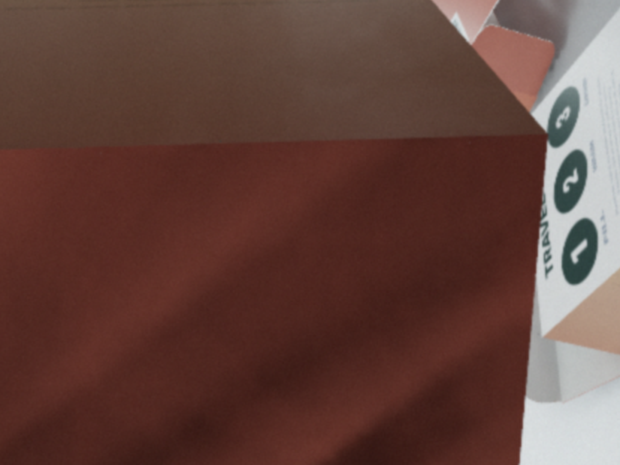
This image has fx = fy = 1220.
Q1. What is the true 3D distance from the spot at pixel <408, 225> to the spot at pixel <112, 14>?
A1. 51 millimeters.

Q2. Guess how far the spot at pixel <610, 201> is from the lens.
A2. 492 millimeters.

Q3. At what distance from the camera does the spot at pixel <177, 120> appear?
A3. 95 millimeters.

Q4. Please report the distance between the lens and the spot at pixel <112, 14>.
A4. 130 millimeters.

Q5. What's the z-distance of the spot at pixel <408, 225> from the camera?
A5. 94 millimeters.

Q6. how far away is the spot at pixel <112, 271> from the camera in this shot
A6. 93 millimeters.

